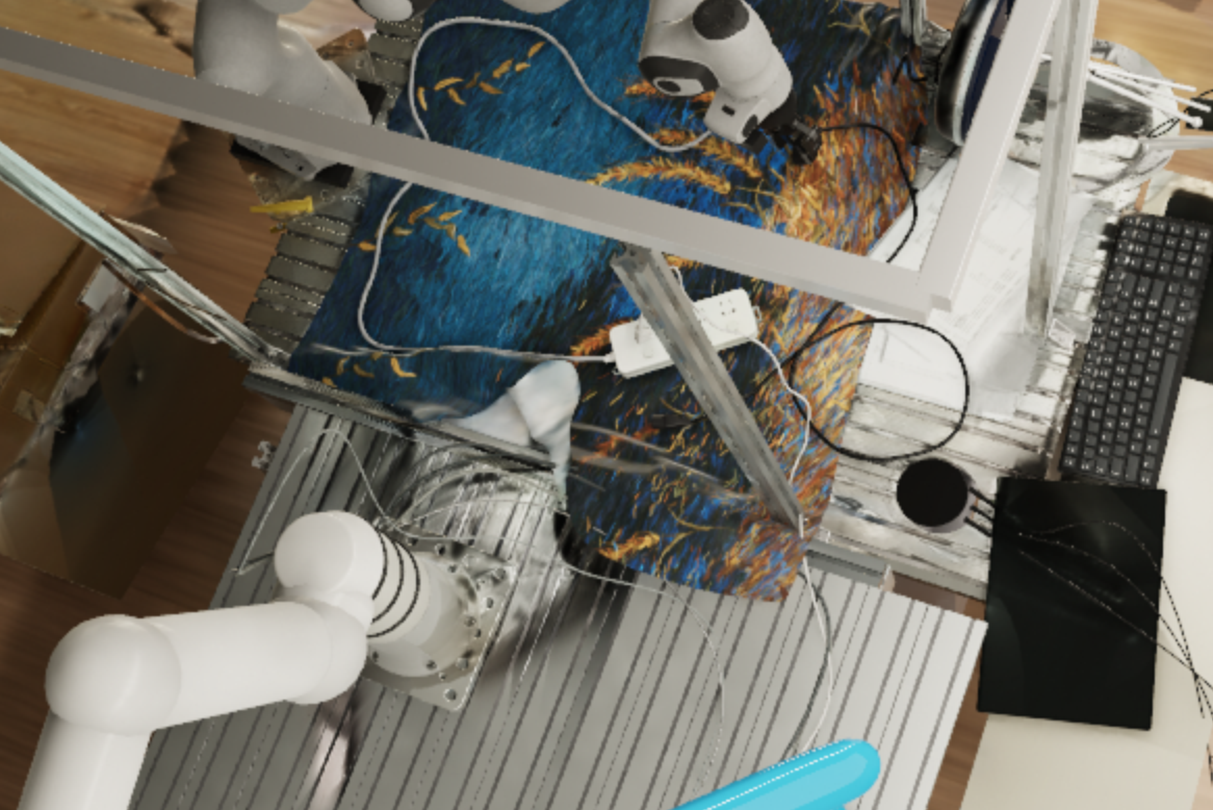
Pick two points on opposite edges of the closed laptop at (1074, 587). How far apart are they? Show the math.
Physical size ~ 31.6 cm
Edges: (1063, 722), (1083, 483)
Size in pixels = sqrt((1083 - 1063)**2 + (722 - 483)**2) = 240 px
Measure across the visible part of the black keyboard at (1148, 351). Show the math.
Physical size ~ 12.7 cm
Edges: (1090, 338), (1185, 360)
Size in pixels = sqrt((1185 - 1090)**2 + (360 - 338)**2) = 98 px
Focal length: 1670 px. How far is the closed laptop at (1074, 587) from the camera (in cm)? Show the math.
Distance = focal length * physical size / size in pixels = 1670 * 31.6 / 240 = 219.9 cm
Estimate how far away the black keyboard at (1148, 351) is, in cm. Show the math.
Distance = focal length * physical size / size in pixels = 1670 * 12.7 / 98 = 216.4 cm
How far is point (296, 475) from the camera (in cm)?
242.4
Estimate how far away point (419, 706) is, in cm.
228.5
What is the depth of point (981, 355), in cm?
231.1
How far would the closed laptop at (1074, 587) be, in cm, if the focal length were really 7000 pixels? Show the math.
Distance = focal length * physical size / size in pixels = 7000 * 31.6 / 240 = 921.7 cm
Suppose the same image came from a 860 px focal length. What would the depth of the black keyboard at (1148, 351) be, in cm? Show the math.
Distance = focal length * physical size / size in pixels = 860 * 12.7 / 98 = 111.4 cm
